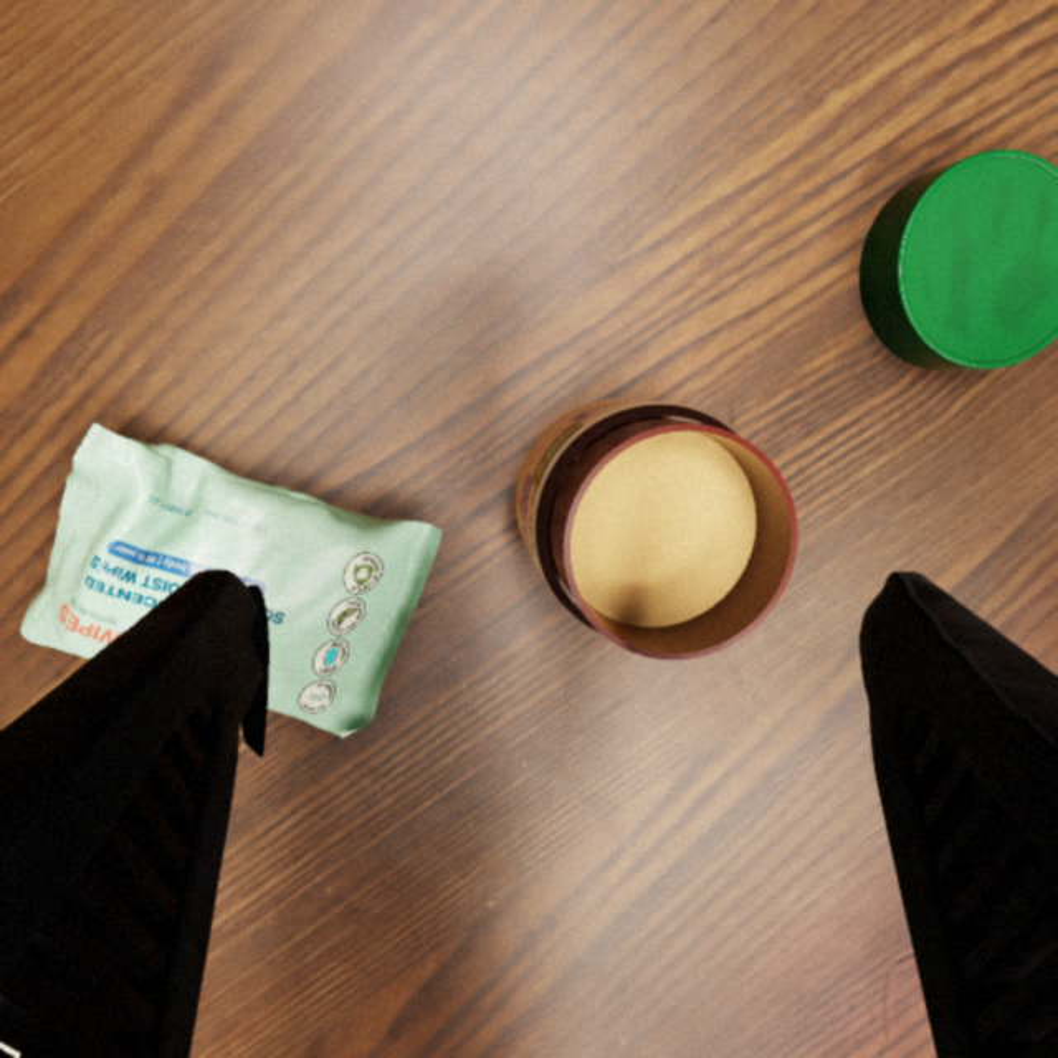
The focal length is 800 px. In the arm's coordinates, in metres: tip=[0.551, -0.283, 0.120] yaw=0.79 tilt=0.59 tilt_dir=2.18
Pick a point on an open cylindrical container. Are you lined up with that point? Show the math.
Open cylindrical container: pixel (683, 523)
Going straight down, the gripper lands at: (477, 467)
Gap right in the picture ~ 0.052 m
Gap up in the picture ~ -0.009 m
Picture right, in the arm's axes = (cos(yaw), sin(yaw)) = (cos(0.79), sin(0.79)) = (0.704, 0.710)
Picture up, in the arm's axes = (-sin(yaw), cos(yaw)) = (-0.710, 0.704)
Move = gap right * picture right + gap up * picture up = 0.052 * (0.704, 0.710) + (-0.009) * (-0.710, 0.704) = (0.043, 0.031) m
New position = tip + move = (0.551, -0.283) + (0.043, 0.031) = (0.594, -0.252) m
Length of the move = sqrt(0.043**2 + 0.031**2) = 0.053 m
Lined up (within 0.02 m)? 0.053 >= 0.02, so no
